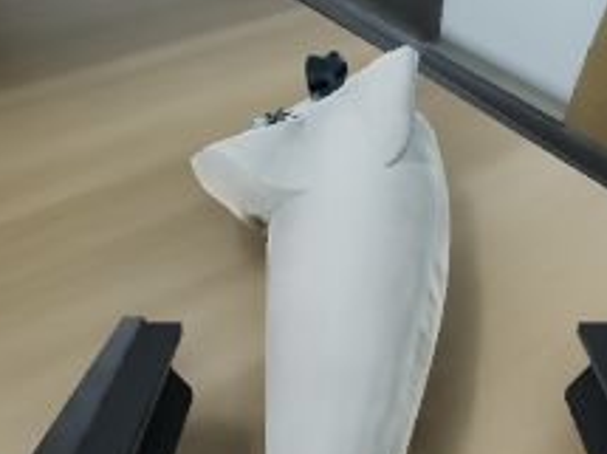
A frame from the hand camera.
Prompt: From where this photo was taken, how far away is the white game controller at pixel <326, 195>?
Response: 0.139 meters

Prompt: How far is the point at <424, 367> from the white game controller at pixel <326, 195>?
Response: 0.042 meters

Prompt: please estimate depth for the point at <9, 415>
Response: 0.154 meters

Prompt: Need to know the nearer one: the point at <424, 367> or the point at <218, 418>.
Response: the point at <424, 367>

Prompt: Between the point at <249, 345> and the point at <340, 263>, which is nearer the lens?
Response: the point at <340, 263>

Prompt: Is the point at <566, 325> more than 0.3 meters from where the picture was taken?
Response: no

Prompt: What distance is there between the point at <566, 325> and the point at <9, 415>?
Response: 0.137 meters

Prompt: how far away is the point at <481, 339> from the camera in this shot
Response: 0.159 meters

